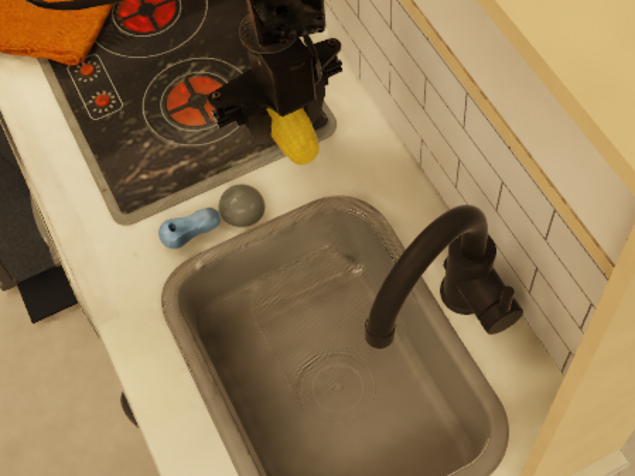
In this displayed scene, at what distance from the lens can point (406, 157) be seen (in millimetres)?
765

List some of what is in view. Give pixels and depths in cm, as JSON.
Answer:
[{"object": "blue-handled toy", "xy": [234, 205], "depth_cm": 73.3}, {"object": "tap lever", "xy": [509, 317], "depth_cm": 64.7}, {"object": "tap spout", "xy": [391, 304], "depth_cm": 56.6}]

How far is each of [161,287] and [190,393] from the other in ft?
0.28

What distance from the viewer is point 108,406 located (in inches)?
55.08

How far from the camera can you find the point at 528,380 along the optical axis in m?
0.67

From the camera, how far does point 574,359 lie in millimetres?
434

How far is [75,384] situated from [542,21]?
4.084 ft

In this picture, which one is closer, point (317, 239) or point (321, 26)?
point (321, 26)

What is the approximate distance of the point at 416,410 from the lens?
729 millimetres

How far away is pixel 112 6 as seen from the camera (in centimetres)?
85.4

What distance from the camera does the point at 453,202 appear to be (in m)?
0.73

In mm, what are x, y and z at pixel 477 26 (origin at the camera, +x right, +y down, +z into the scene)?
(67, -88, 408)

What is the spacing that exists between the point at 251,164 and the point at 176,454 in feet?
0.76

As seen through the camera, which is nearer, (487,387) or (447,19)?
(447,19)

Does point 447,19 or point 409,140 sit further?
point 409,140

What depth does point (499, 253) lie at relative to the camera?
68.3 cm

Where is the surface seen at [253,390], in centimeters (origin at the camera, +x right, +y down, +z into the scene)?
(-4.8, 11.6, 74.4)

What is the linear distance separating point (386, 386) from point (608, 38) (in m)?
0.50
